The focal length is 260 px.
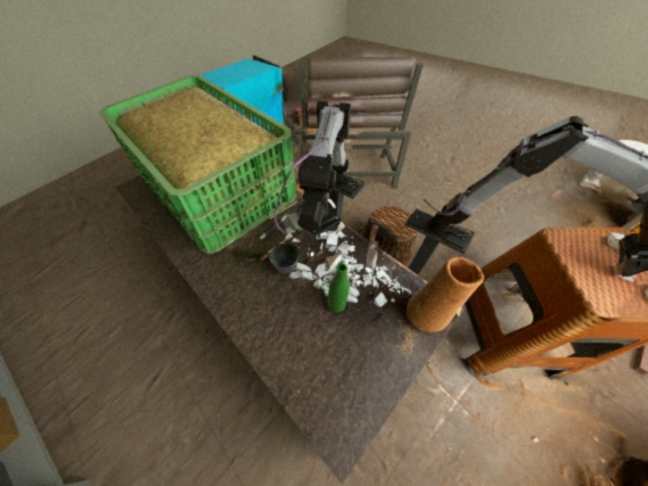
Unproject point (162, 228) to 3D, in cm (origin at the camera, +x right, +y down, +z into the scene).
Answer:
(-64.6, -6.0, 95.9)

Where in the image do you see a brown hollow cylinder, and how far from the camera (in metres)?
(434,313), 0.688 metres

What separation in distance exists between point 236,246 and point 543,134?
0.943 m

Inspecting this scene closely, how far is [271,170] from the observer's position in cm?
86.0

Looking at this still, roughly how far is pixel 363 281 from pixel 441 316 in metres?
0.246

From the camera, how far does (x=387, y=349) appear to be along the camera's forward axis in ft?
2.419

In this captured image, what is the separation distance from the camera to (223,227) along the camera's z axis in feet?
2.819

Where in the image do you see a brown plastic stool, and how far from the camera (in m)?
[558,262], 0.782 m

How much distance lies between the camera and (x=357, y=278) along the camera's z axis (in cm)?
85.3

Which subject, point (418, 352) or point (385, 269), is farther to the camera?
point (385, 269)

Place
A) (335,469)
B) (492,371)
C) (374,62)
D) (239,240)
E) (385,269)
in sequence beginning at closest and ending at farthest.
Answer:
1. (335,469)
2. (385,269)
3. (239,240)
4. (492,371)
5. (374,62)

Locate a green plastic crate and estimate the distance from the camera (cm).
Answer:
(196, 211), 73.3 cm

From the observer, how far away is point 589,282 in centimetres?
74.2

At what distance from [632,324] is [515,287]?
2.097 ft

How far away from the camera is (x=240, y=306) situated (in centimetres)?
79.0

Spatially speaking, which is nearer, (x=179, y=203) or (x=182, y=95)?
(x=179, y=203)

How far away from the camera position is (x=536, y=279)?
0.847 m

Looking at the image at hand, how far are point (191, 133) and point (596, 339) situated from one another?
136.8 centimetres

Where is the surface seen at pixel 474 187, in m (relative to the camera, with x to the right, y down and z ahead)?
(0.440, -0.171, 0.804)

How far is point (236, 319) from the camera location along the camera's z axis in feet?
2.516
